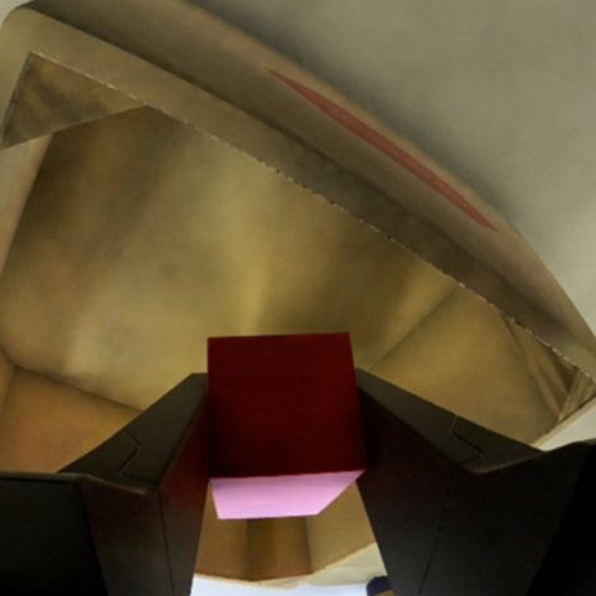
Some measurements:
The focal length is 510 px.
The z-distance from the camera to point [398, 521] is 8 centimetres.
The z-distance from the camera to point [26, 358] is 15 centimetres.
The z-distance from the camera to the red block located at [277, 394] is 9 centimetres.
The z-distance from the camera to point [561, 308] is 10 centimetres.
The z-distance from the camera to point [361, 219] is 6 centimetres.
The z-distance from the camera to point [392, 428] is 8 centimetres.
